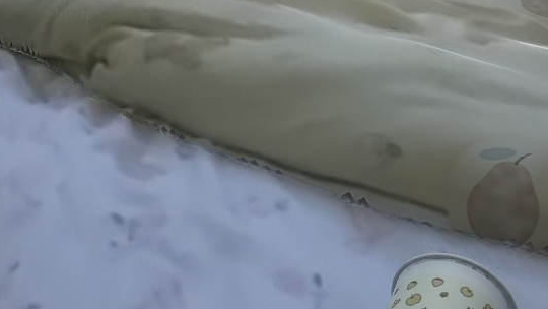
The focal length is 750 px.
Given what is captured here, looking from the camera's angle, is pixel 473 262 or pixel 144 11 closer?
pixel 473 262

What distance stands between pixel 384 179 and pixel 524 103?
123mm

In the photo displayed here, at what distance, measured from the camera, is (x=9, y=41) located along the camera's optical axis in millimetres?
820

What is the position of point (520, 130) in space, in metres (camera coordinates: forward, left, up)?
(0.542, -0.178, 0.017)

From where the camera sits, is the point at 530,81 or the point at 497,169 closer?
the point at 497,169

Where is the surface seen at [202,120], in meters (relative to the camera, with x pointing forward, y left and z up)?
(0.633, 0.060, 0.028)

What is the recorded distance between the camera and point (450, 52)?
0.666 metres

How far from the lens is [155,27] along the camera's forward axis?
0.693 meters

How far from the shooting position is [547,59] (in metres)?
0.661

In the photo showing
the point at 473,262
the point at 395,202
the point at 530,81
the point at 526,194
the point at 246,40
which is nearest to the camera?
the point at 473,262

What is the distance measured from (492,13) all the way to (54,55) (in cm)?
47.7

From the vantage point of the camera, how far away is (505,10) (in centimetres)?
84.9

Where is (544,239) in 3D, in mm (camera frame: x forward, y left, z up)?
(513, -186, -58)

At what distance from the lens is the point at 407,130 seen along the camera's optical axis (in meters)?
0.561

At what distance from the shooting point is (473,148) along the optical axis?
54.1cm

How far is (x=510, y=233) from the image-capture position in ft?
1.716

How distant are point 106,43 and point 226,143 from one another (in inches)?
7.02

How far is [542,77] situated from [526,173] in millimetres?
136

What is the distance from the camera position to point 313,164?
1.917 ft

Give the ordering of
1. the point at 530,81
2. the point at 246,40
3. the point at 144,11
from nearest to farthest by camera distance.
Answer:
the point at 530,81 → the point at 246,40 → the point at 144,11

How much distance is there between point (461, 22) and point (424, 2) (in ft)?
0.189

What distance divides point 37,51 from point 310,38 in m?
0.310
